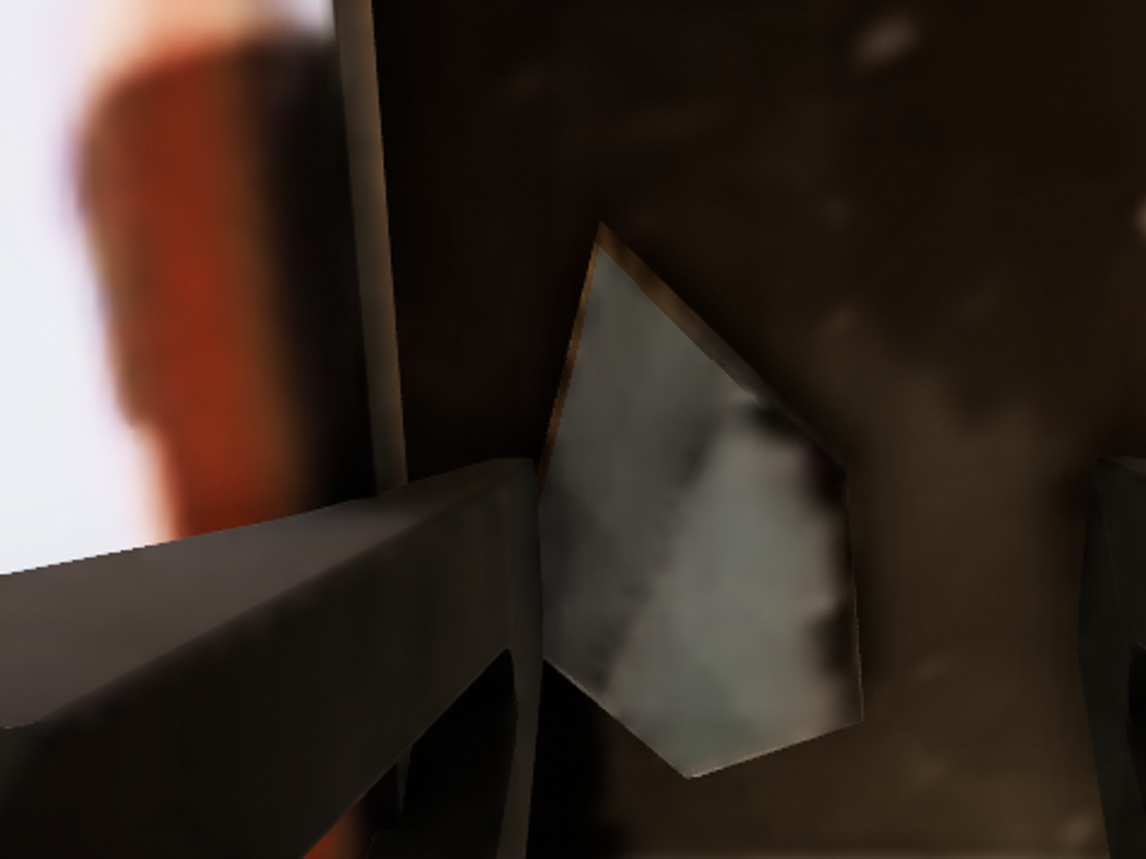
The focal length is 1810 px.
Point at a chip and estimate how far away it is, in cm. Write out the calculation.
Location: (722, 647)
Edges: (538, 507), (846, 487)
Span in the image = sqrt((846 - 538)^2 + (507 - 487)^2) = 309 px
Real span ≈ 2.0 cm
Distance from the camera = focal length * real span / span in the image = 1810 * 2.0 / 309 = 11.7 cm
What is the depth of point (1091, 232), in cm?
11.2
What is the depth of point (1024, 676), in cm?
12.6
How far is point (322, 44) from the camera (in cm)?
7.9
